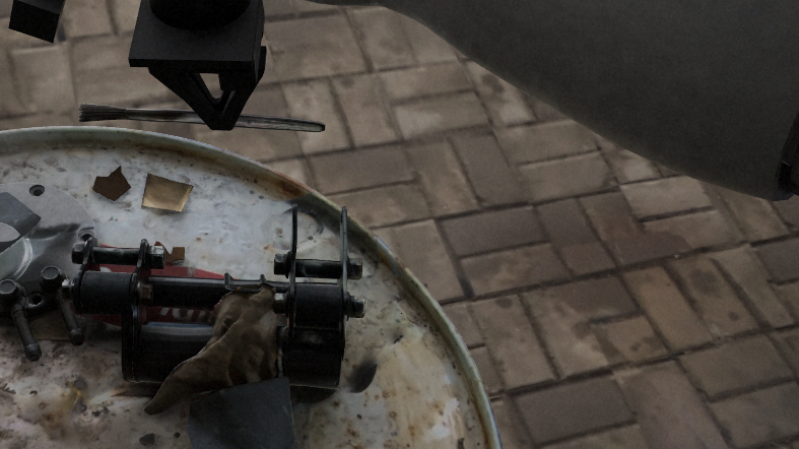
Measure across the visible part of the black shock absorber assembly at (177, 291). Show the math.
True size ≈ 19.5 cm
Edge pixels: (60, 288), (365, 297)
Apparent size = √((365 - 60)² + (297 - 288)²) = 305 px
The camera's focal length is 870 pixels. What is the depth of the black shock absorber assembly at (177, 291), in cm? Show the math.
Depth = focal length × true size / apparent size = 870 × 19.5 / 305 = 55.6 cm
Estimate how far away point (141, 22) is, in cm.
47.6
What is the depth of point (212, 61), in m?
0.461
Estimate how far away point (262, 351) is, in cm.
56.8
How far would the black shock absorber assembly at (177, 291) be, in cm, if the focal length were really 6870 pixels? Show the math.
Depth = focal length × true size / apparent size = 6870 × 19.5 / 305 = 439.2 cm
